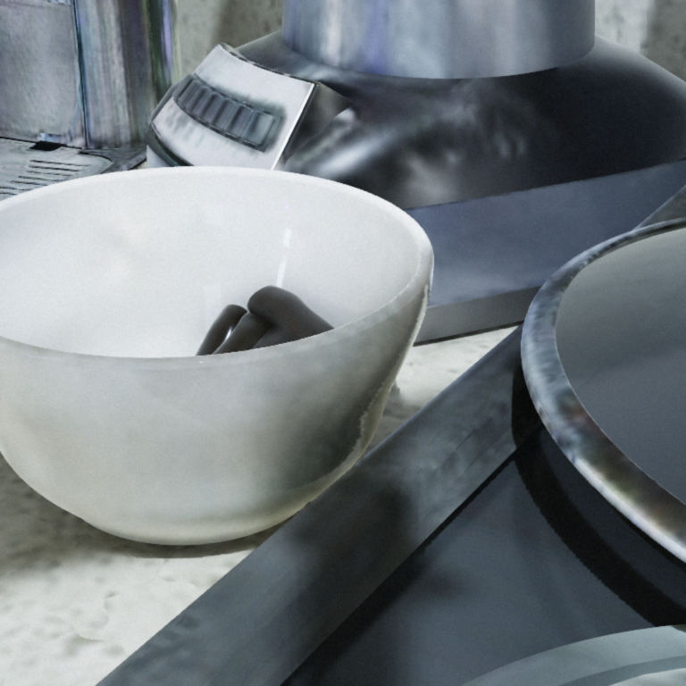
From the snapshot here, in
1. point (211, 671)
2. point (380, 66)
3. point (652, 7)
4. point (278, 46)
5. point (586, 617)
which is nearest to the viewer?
point (211, 671)

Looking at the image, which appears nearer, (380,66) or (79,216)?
(79,216)

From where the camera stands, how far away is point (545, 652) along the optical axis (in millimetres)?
293

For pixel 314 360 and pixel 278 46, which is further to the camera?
pixel 278 46

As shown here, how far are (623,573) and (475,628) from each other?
4.2 centimetres

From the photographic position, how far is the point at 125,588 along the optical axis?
39.6 cm

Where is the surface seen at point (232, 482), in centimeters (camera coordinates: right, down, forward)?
(-3.1, 3.9, 38.2)

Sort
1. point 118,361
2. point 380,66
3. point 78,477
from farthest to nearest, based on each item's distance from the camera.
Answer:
point 380,66 → point 78,477 → point 118,361

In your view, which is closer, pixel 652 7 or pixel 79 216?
pixel 79 216

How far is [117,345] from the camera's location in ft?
1.600

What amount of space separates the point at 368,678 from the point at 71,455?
0.408 feet

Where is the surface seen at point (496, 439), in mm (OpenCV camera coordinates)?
(42, 26, 368)

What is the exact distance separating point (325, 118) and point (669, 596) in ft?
0.834

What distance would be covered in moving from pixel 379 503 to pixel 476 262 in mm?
222

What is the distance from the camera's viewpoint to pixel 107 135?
693 mm

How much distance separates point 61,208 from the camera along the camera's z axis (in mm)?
472

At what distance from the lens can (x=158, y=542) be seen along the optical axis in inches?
16.28

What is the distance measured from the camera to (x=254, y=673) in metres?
0.284

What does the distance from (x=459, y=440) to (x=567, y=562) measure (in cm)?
4.5

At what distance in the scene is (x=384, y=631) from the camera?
306mm

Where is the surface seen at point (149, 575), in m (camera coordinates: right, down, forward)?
(-0.057, 0.069, 0.402)

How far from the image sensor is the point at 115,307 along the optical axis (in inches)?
19.13

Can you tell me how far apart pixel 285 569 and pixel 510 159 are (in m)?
0.263
